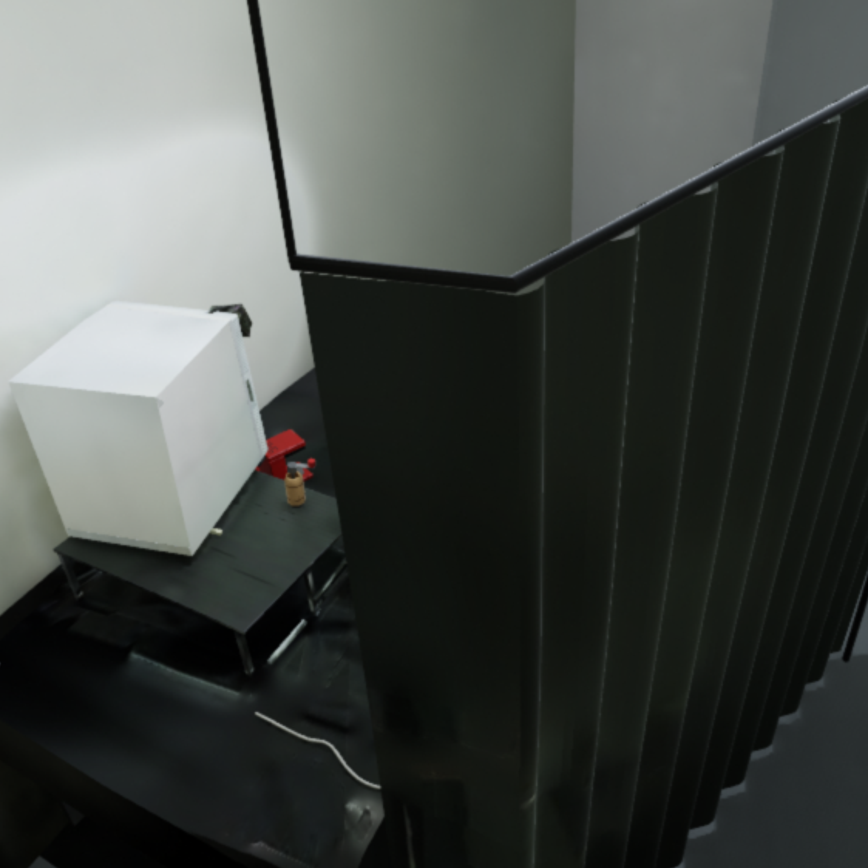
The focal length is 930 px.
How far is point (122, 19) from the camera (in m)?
2.243
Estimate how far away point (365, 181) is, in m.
3.378
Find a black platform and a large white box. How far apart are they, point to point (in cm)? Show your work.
Black platform: pixel (221, 570), depth ≈ 227.2 cm
Large white box: pixel (102, 437), depth ≈ 211.5 cm
Difference in the image plane ≈ 39.3 cm
Depth difference = 227.2 - 211.5 = 15.7 cm
Total distance = sqrt(difference in the image plane^2 + depth difference^2) = sqrt(39.3^2 + 15.7^2) = 42.3 cm
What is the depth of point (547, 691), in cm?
145.7
